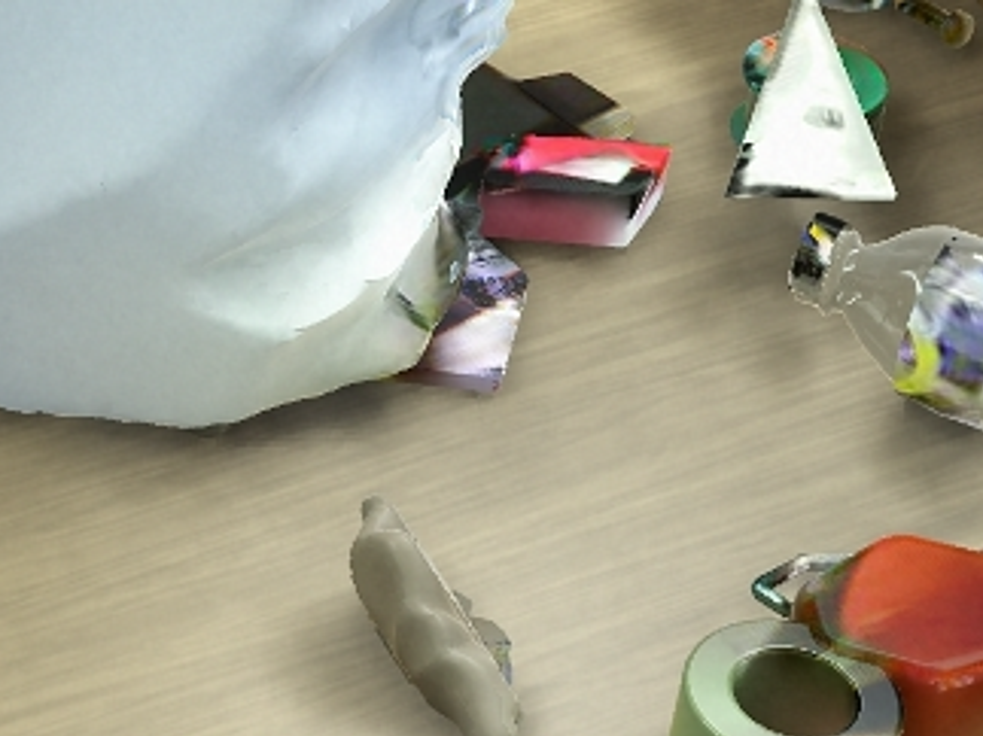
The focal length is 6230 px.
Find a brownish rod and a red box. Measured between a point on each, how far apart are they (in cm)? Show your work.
Brownish rod: pixel (957, 25), depth ≈ 256.1 cm
Red box: pixel (531, 196), depth ≈ 242.6 cm
Offset across the image ≈ 19.5 cm
Depth offset = 256.1 - 242.6 = 13.5 cm
Straight-line distance = sqrt(offset across the image^2 + depth offset^2) = sqrt(19.5^2 + 13.5^2) = 23.7 cm
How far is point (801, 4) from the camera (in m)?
2.468
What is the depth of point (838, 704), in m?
2.204
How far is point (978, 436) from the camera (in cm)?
238.8
